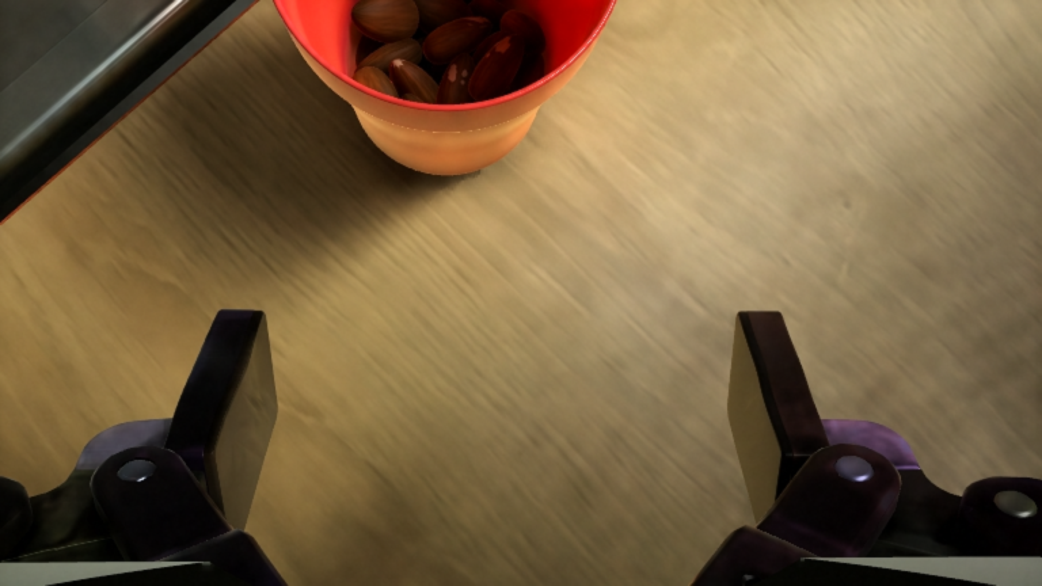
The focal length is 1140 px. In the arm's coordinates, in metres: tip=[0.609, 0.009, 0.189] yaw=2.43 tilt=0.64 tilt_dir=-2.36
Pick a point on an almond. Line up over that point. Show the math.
Almond: pixel (479, 87)
Going straight down, the gripper lands at: (481, 360)
Gap right in the picture: about -0.002 m
Gap up in the picture: about 0.071 m
Picture right, in the arm's axes = (cos(yaw), sin(yaw)) = (cos(2.43), sin(2.43)) = (-0.757, 0.653)
Picture up, in the arm's axes = (-sin(yaw), cos(yaw)) = (-0.653, -0.757)
Move = gap right * picture right + gap up * picture up = -0.002 * (-0.757, 0.653) + 0.071 * (-0.653, -0.757) = (-0.045, -0.055) m
New position = tip + move = (0.609, 0.009) + (-0.045, -0.055) = (0.564, -0.046) m
Distance to move = sqrt((-0.045)^2 + (-0.055)^2) = 0.071 m
Lined up before moving (within 0.02 m)? 0.071 >= 0.02, so no
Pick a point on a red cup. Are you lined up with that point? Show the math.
Red cup: pixel (466, 134)
Going straight down, the gripper lands at: (481, 360)
Gap right in the picture: about -0.006 m
Gap up in the picture: about 0.047 m
Picture right, in the arm's axes = (cos(yaw), sin(yaw)) = (cos(2.43), sin(2.43)) = (-0.757, 0.653)
Picture up, in the arm's axes = (-sin(yaw), cos(yaw)) = (-0.653, -0.757)
Move = gap right * picture right + gap up * picture up = -0.006 * (-0.757, 0.653) + 0.047 * (-0.653, -0.757) = (-0.026, -0.039) m
New position = tip + move = (0.609, 0.009) + (-0.026, -0.039) = (0.583, -0.030) m
Distance to move = sqrt((-0.026)^2 + (-0.039)^2) = 0.047 m
Lined up (within 0.02 m)? 0.047 >= 0.02, so no
